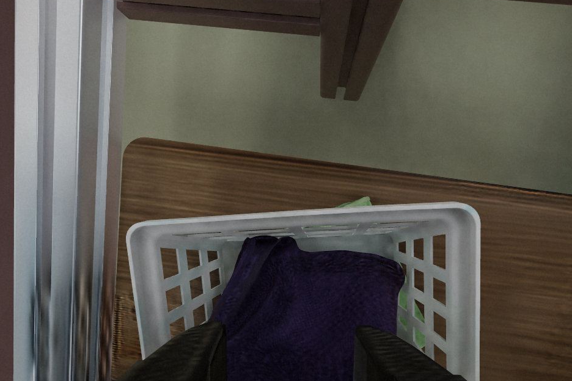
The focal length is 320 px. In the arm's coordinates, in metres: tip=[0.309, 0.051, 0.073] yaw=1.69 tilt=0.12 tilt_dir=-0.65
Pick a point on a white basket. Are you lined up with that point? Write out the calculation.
White basket: at (143, 272)
Spot straight below the gripper: (304, 285)
Gap right in the picture ≈ -0.074 m
Gap up in the picture ≈ 0.016 m
Picture right, in the arm's axes = (cos(yaw), sin(yaw)) = (cos(1.69), sin(1.69)) = (-0.119, 0.993)
Picture up, in the arm's axes = (-sin(yaw), cos(yaw)) = (-0.993, -0.119)
Move = gap right × picture right + gap up × picture up = -0.074 × (-0.119, 0.993) + 0.016 × (-0.993, -0.119) = (-0.007, -0.075) m
Target = tip + move = (0.309, 0.051) + (-0.007, -0.075) = (0.302, -0.024) m
Distance to move = √((-0.007)² + (-0.075)²) = 0.075 m
Lined up (within 0.02 m)? 0.075 ≥ 0.02, so no
